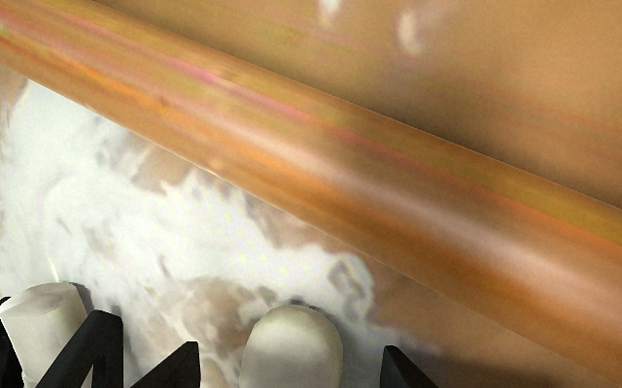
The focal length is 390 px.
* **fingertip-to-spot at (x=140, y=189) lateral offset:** 1.9 inches left.
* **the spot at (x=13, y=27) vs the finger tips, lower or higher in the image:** Higher.
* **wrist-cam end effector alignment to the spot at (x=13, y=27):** 2.5 inches left, 3.3 inches up.
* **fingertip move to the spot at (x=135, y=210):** 2.1 inches left, 1.1 inches up, 1.5 inches forward.
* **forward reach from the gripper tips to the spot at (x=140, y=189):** 1.5 inches.
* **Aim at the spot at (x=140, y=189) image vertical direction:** Up.
